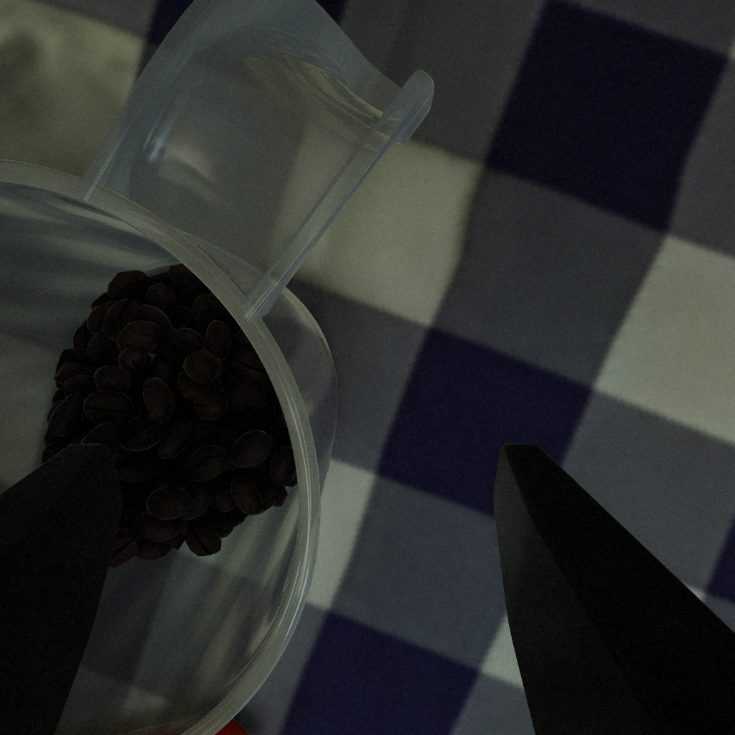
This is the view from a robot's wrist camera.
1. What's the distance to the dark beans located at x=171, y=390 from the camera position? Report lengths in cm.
13.9 centimeters
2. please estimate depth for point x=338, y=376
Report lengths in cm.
16.3 centimeters
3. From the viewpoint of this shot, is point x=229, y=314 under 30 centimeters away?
yes
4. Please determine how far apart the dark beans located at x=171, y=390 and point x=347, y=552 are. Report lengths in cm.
6.4 centimeters
